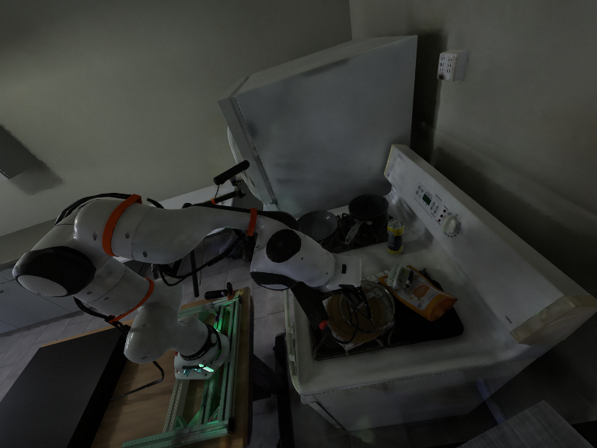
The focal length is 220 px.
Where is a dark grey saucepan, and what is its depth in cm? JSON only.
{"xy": [368, 210], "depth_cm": 102.7}
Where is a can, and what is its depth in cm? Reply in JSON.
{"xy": [398, 224], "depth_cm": 77.9}
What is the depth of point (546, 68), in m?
0.505
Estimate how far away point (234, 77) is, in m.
1.718
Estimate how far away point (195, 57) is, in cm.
161.1
